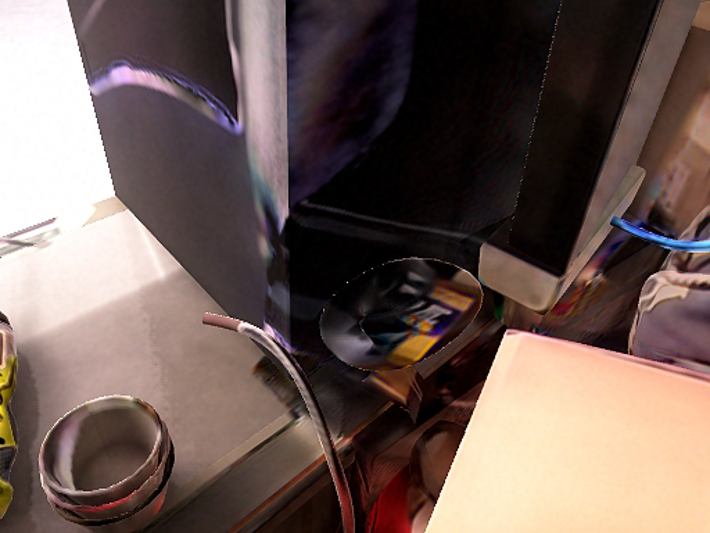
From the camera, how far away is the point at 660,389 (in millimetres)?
482

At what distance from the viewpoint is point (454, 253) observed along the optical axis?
0.66m

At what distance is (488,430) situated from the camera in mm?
481

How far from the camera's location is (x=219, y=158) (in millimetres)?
476

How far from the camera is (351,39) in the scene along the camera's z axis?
0.38 meters

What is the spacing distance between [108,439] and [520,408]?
342 mm

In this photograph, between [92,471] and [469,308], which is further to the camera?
[469,308]

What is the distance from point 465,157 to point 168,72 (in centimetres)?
28.5

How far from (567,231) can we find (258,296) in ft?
0.94

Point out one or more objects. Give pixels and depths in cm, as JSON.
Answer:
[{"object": "dark rounded shell", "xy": [418, 290], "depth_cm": 52.6}, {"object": "black rectangular panel", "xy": [608, 129], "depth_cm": 44.4}, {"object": "curved cable", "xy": [318, 422], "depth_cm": 48.6}]

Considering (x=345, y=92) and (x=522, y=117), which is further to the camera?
(x=522, y=117)

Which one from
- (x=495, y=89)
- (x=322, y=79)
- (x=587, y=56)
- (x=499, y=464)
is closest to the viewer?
(x=322, y=79)

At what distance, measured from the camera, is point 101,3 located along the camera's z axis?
54.0 cm

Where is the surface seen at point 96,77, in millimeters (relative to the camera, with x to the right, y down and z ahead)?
(-291, -213, 638)

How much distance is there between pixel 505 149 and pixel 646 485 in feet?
1.14

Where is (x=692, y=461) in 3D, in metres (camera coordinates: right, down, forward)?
(0.261, 0.151, 0.438)

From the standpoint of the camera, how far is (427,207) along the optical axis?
22.04 inches

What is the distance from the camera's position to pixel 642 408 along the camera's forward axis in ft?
1.55
